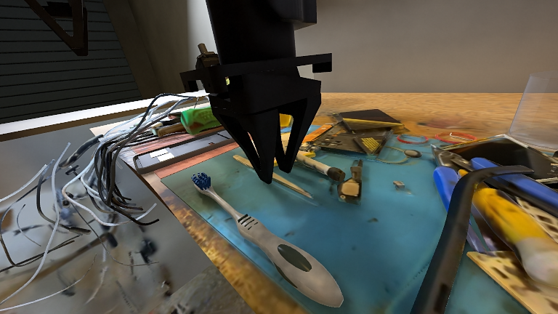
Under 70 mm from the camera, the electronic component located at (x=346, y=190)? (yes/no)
No

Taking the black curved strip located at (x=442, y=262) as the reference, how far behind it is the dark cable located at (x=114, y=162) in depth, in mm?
211 mm

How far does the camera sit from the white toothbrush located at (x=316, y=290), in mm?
82 mm

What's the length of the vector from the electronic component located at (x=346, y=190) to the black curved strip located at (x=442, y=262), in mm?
70 mm

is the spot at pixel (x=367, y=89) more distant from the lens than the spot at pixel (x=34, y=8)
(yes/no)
Yes

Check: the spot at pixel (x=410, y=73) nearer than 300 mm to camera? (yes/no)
No

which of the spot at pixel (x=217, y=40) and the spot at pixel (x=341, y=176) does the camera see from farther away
The spot at pixel (x=341, y=176)

